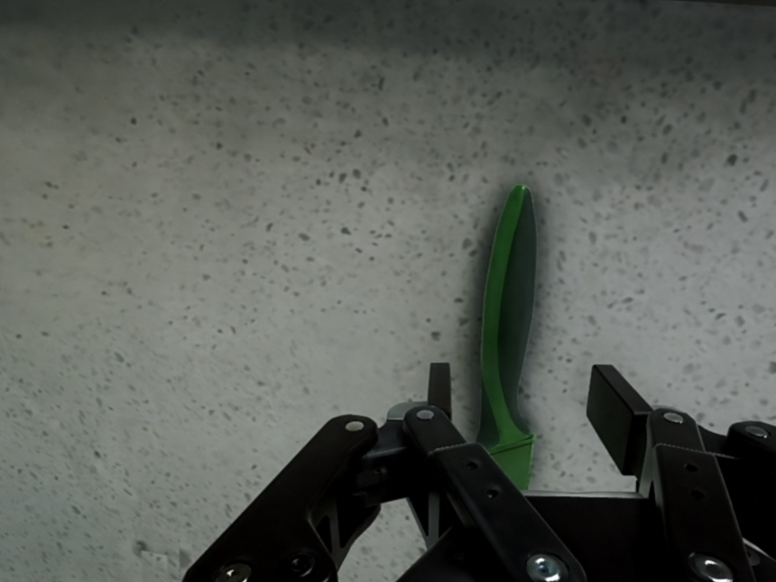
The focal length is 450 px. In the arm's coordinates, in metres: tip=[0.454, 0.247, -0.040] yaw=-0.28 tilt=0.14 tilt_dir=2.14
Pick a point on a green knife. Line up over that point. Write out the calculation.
Green knife: pixel (502, 323)
Where the gripper would land: (513, 365)
Gap right in the picture ≈ -0.006 m
Gap up in the picture ≈ 0.019 m
Picture right, in the arm's axes = (cos(yaw), sin(yaw)) = (cos(-0.28), sin(-0.28)) = (0.961, -0.276)
Picture up, in the arm's axes = (-sin(yaw), cos(yaw)) = (0.276, 0.961)
Move = gap right × picture right + gap up × picture up = -0.006 × (0.961, -0.276) + 0.019 × (0.276, 0.961) = (-0.001, 0.020) m
New position = tip + move = (0.454, 0.247) + (-0.001, 0.020) = (0.453, 0.267) m
Length of the move = √((-0.001)² + 0.020²) = 0.02002 m
Already lined up (within 0.02 m)? 0.02002 ≥ 0.02, so no
